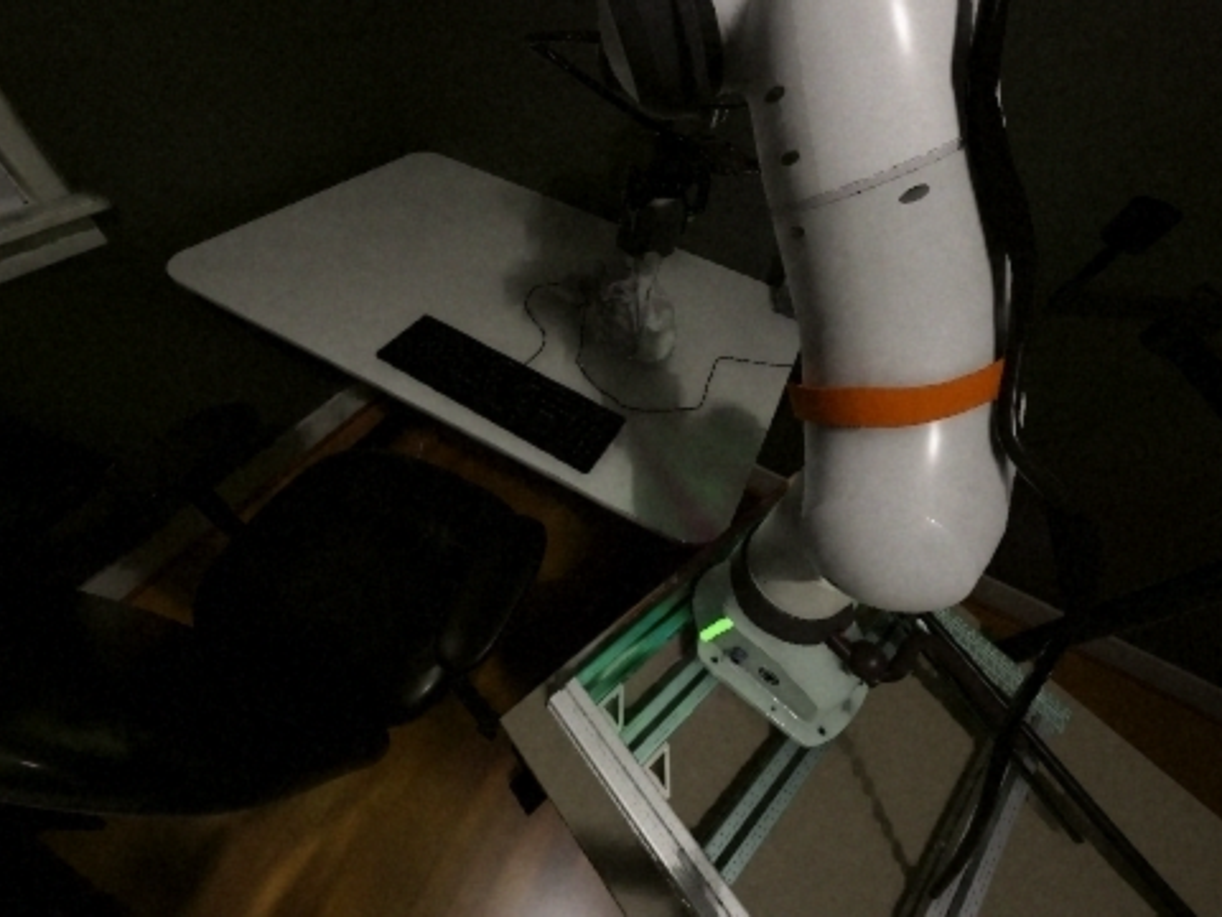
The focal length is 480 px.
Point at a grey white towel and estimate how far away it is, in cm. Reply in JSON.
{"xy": [632, 319], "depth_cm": 94.3}
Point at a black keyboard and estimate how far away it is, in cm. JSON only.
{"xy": [418, 347], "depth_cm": 87.1}
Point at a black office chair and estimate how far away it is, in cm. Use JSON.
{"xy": [276, 711], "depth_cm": 46.0}
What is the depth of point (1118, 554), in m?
1.260
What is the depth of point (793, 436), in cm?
150.5
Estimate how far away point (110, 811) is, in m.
0.296
